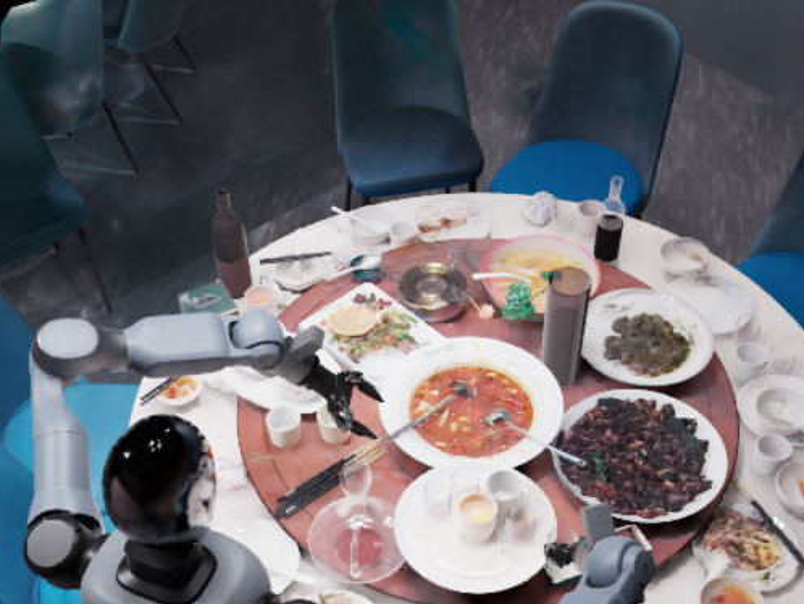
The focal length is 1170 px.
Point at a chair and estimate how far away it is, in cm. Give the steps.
Position in the image: (391, 117)
Edge pixels: (335, 106), (466, 89)
Size in the image = sqrt((466 - 335)**2 + (106 - 89)**2) = 132 px
True size ~ 44.4 cm
Depth = focal length * true size / size in the image = 1170 * 44.4 / 132 = 393.5 cm
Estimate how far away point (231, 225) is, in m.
2.73
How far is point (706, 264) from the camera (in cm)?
283.4
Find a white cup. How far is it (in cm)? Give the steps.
Position in the image: (289, 436)
Edge pixels: (283, 405), (283, 448)
Size in the image = 448 - 405 = 43 px
True size ~ 9.2 cm
Depth = focal length * true size / size in the image = 1170 * 9.2 / 43 = 250.3 cm
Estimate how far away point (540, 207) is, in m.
3.02
